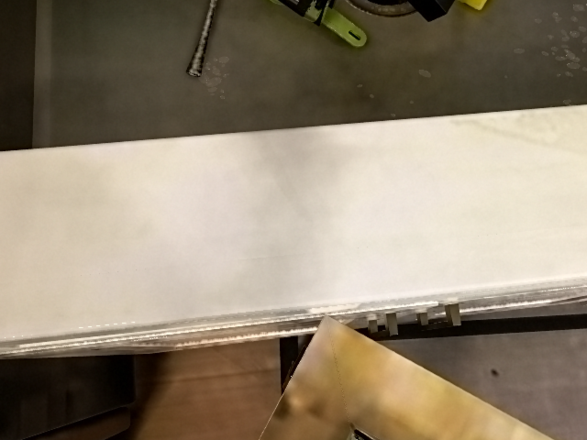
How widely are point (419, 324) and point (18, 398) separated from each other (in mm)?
484

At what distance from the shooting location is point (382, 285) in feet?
0.750

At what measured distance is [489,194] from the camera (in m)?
0.238

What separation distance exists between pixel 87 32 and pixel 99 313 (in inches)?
15.23

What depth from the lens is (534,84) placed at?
20.06 inches

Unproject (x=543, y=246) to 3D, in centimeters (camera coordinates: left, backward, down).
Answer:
(-11.4, -23.2, 1.2)

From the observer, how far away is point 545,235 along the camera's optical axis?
0.233m

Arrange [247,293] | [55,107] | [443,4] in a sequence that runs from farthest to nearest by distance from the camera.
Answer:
[55,107] → [443,4] → [247,293]

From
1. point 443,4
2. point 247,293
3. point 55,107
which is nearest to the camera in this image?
point 247,293

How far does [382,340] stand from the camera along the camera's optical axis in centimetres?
111.0

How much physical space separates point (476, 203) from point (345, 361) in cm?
20.8

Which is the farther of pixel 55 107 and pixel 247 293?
pixel 55 107

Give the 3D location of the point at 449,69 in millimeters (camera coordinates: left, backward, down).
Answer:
(-158, -516, -152)

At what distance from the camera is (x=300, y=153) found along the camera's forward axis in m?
0.243

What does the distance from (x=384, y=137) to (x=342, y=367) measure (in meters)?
0.219

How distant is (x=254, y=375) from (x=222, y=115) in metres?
0.737

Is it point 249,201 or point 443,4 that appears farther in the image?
point 443,4

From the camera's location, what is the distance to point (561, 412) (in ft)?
3.511

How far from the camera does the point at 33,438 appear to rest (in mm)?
687

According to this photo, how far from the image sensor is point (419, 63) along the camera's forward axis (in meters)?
0.519

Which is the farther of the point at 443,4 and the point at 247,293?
the point at 443,4

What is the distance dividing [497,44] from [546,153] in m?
0.330

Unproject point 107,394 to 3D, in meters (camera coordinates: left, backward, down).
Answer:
(0.313, -0.929, 0.298)
